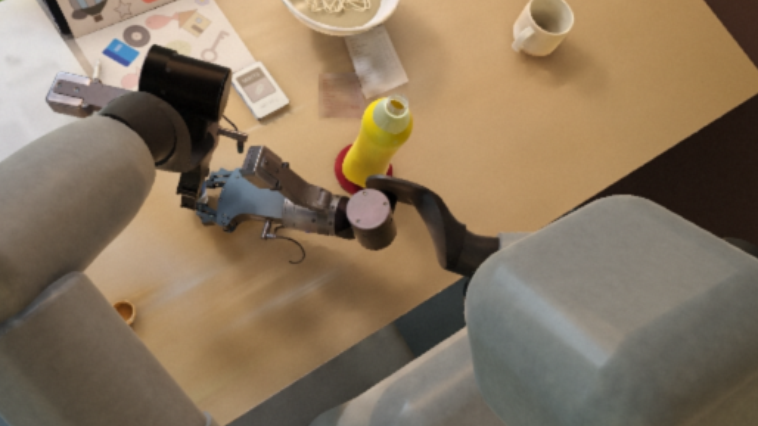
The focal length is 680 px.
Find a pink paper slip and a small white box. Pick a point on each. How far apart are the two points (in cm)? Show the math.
Pink paper slip: pixel (344, 92), depth ≈ 110.2 cm
Small white box: pixel (257, 95), depth ≈ 105.4 cm
Gap across the image ≈ 13.1 cm
Depth gap = 110.2 - 105.4 = 4.8 cm
Distance = √(gap across the image² + depth gap²) = √(13.1² + 4.8²) = 14.0 cm
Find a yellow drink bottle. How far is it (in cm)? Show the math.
Pixel: (391, 127)
Opposite edges: (360, 130), (399, 147)
Apparent size = √((399 - 360)² + (147 - 130)²) = 43 px
Real size ≈ 5.7 cm
Distance = focal length · real size / apparent size = 680 · 5.7 / 43 = 90.1 cm
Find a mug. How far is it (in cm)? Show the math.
Pixel: (543, 22)
Opposite edges: (521, 13), (561, 40)
Apparent size = √((561 - 521)² + (40 - 13)²) = 48 px
Real size ≈ 8.3 cm
Distance = focal length · real size / apparent size = 680 · 8.3 / 48 = 117.6 cm
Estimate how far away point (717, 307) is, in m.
0.324
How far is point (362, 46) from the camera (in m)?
1.140
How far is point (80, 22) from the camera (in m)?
1.018
